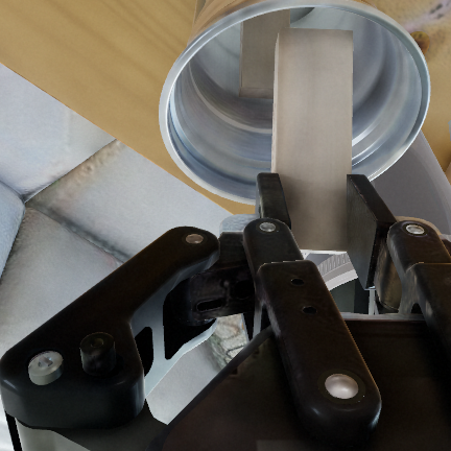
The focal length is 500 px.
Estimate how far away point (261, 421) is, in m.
0.075
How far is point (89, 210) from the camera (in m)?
1.262
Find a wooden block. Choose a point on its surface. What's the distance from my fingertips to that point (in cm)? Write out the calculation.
Where the fingertips would meet: at (308, 199), depth ≈ 17.1 cm
Wooden block: at (310, 149), depth ≈ 16.6 cm
Forward = object depth - fingertip depth = 16.6 - 17.1 = -0.5 cm
Right of the fingertips ≈ 0.0 cm
Down from the fingertips ≈ -1.6 cm
Total distance = √(forward² + right² + down²) = √((-0.5)² + 0.0² + (-1.6)²) = 1.7 cm
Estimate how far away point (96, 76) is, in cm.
31.7
